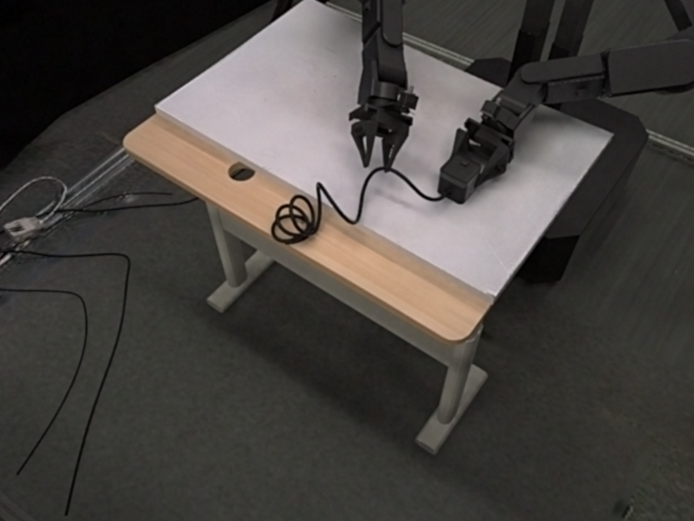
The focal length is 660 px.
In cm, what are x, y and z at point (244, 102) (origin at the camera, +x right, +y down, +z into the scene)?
(-21.1, -32.7, 137.9)

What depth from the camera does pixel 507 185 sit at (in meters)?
1.23

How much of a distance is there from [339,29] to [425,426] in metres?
0.97

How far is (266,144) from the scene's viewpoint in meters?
1.30

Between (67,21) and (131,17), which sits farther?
(131,17)

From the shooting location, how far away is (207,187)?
126.3 centimetres

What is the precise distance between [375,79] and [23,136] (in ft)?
4.98

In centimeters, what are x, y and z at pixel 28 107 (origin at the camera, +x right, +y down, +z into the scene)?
(-102.6, -49.3, 217.7)

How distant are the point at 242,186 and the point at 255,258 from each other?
69.0cm

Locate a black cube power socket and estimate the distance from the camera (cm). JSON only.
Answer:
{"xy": [450, 174], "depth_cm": 117.3}

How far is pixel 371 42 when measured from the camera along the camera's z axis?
120.9 centimetres

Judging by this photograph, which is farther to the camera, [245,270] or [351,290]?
[245,270]

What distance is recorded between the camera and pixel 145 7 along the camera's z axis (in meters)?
2.32

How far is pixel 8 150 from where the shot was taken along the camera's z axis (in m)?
2.16

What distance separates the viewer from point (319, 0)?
2.68m

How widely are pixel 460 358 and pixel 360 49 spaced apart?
72.4cm

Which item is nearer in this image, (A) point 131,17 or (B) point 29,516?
(B) point 29,516

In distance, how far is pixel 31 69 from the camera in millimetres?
2115
